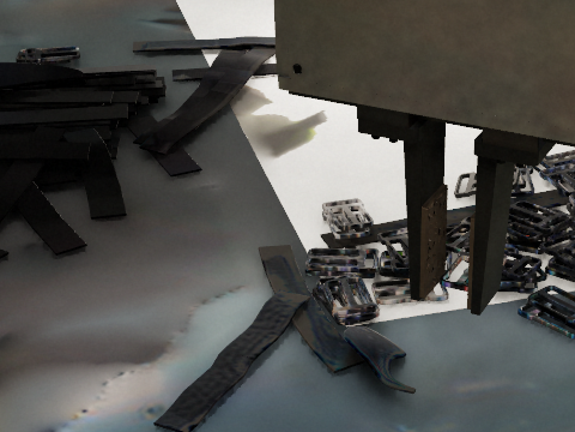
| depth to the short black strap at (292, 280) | 70.2 cm. |
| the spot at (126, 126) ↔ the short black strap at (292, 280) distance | 21.2 cm. |
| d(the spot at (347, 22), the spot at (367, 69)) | 2.0 cm. |
